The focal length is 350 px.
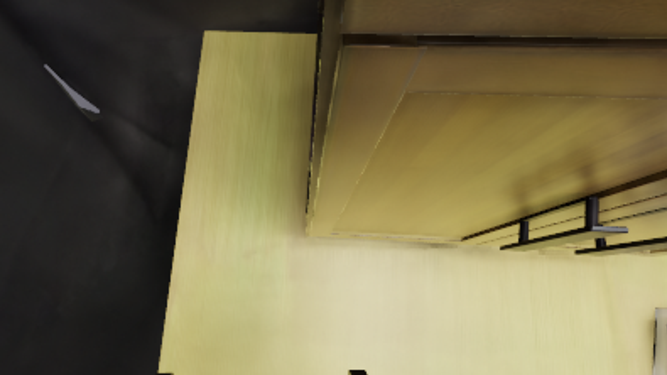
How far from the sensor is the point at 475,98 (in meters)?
0.196

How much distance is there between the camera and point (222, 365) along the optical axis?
1.970 feet

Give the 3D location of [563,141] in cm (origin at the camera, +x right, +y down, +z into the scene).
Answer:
(13.7, -2.7, 24.5)

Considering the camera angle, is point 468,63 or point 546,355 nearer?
point 468,63

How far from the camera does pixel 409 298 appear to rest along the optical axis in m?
0.674

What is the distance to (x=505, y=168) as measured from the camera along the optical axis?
11.49 inches

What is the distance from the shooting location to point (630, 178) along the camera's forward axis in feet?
1.022

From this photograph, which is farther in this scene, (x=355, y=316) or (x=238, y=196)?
(x=238, y=196)

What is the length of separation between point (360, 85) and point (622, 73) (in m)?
0.104

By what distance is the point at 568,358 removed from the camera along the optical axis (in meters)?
0.672

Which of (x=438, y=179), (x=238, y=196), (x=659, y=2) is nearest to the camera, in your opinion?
(x=659, y=2)

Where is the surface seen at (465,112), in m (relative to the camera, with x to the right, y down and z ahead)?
(0.068, -0.040, 0.209)

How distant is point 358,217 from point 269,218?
0.895 feet

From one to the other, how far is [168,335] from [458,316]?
1.785 ft

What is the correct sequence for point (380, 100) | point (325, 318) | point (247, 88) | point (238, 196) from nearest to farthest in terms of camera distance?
point (380, 100) → point (325, 318) → point (238, 196) → point (247, 88)

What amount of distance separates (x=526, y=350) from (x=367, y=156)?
60.8 cm

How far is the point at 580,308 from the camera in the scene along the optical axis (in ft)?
2.300

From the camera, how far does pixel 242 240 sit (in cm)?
67.1

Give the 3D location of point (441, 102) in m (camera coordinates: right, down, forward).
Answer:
(0.053, -0.043, 0.198)

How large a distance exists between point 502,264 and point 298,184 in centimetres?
41.5

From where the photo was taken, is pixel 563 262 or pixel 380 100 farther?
pixel 563 262

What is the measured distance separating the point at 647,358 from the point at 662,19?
2.581 ft

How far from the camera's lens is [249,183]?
707mm
